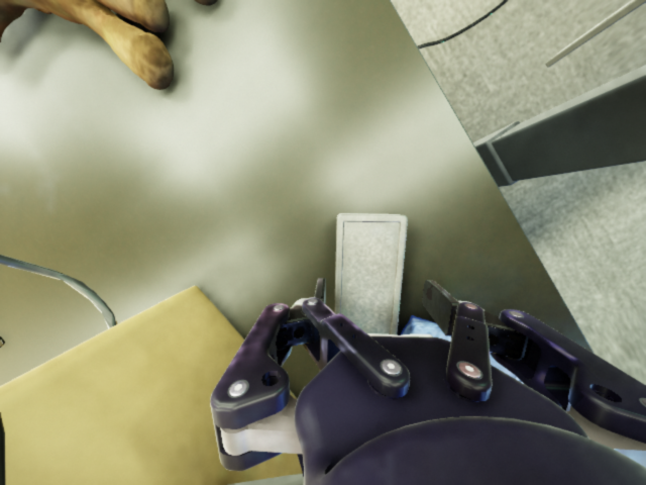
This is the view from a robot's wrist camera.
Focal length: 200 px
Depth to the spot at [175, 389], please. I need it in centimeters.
13.2 centimeters.
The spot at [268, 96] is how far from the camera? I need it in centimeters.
16.9 centimeters.
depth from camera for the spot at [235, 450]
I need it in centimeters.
6.2 centimeters.
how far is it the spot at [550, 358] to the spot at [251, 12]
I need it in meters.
0.286 meters.
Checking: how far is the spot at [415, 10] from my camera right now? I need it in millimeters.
752 millimeters.
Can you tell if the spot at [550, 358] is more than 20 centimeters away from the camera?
Nope.
